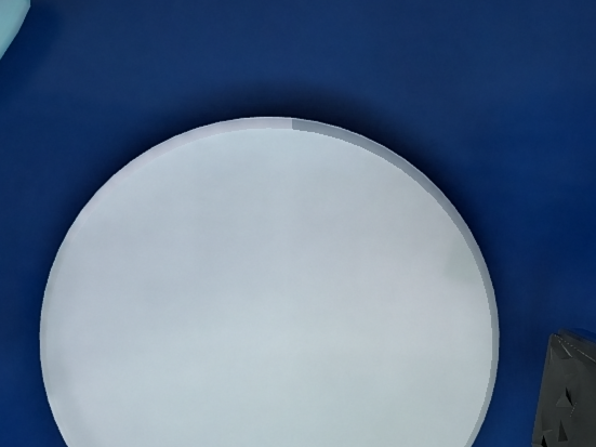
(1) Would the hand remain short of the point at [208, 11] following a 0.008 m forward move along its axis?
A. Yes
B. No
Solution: A. Yes
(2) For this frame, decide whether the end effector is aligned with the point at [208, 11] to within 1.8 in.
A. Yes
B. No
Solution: B. No
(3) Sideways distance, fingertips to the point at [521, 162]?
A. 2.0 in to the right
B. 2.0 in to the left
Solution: A. 2.0 in to the right
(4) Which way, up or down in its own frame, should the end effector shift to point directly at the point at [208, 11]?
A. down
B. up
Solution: B. up
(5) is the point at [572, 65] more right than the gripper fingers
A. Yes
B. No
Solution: A. Yes
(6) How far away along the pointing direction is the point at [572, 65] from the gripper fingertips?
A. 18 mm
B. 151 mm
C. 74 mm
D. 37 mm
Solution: A. 18 mm
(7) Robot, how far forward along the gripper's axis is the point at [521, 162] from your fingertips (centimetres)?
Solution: 1.8 cm
